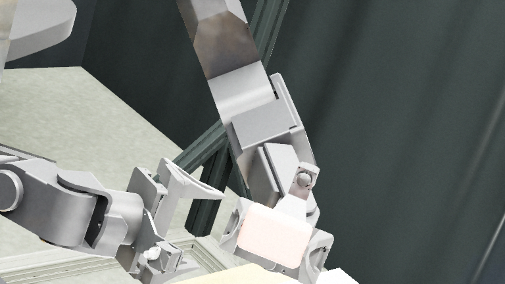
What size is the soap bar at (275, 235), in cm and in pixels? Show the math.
True size ~ 7.7 cm
Opposite edges: (243, 223), (305, 248)
Size in pixels = sqrt((305 - 243)**2 + (248 - 223)**2) = 67 px
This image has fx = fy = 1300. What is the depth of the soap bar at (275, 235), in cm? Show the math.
Depth = focal length * true size / size in pixels = 1300 * 7.7 / 67 = 149.4 cm
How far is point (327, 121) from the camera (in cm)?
325.4
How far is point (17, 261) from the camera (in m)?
2.804
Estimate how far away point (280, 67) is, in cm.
335.5
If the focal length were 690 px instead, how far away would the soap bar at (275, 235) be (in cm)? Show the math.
Depth = focal length * true size / size in pixels = 690 * 7.7 / 67 = 79.3 cm
